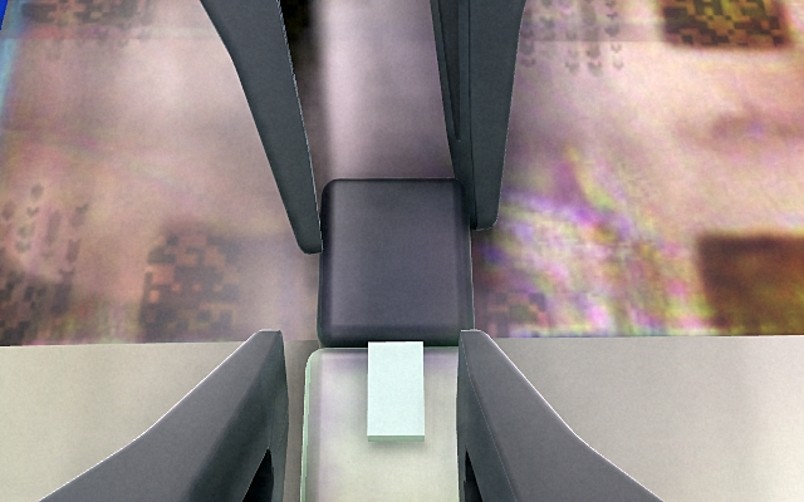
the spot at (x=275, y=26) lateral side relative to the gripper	Left
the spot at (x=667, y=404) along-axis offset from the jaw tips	2.0 cm
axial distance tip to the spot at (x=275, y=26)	3.8 cm
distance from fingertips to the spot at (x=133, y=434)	4.9 cm
